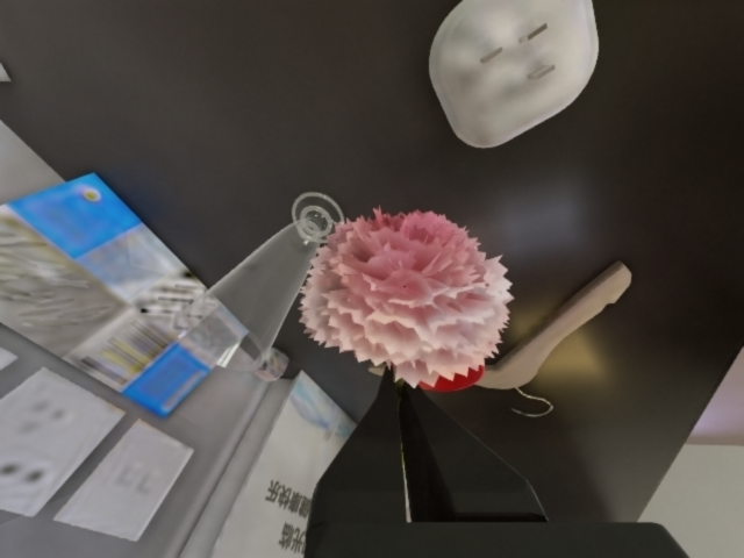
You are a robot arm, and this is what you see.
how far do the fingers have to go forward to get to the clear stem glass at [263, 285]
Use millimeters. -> 28 millimeters
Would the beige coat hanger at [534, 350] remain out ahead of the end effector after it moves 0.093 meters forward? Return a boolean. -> true
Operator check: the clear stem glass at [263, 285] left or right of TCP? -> left
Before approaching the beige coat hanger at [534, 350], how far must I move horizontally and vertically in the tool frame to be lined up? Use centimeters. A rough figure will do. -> 18 centimeters to the right, 9 centimeters down
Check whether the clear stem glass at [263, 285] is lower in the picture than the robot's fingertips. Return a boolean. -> false
